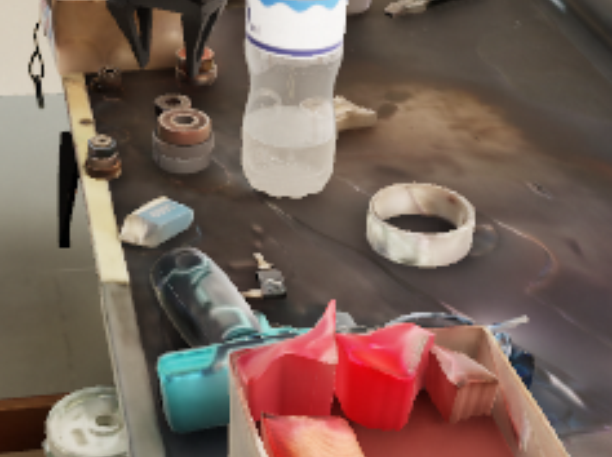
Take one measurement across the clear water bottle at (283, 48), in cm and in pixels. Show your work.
Physical size ~ 7.9 cm
Edges: (245, 47), (342, 51)
Size in the image = sqrt((342 - 245)**2 + (51 - 47)**2) = 97 px
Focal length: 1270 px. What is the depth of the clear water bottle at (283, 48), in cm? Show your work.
Depth = focal length * physical size / size in the image = 1270 * 7.9 / 97 = 103.4 cm
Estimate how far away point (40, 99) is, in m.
1.69
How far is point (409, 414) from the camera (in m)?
0.75
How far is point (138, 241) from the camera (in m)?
1.03
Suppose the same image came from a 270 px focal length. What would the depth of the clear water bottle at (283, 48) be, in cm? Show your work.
Depth = focal length * physical size / size in the image = 270 * 7.9 / 97 = 22.0 cm
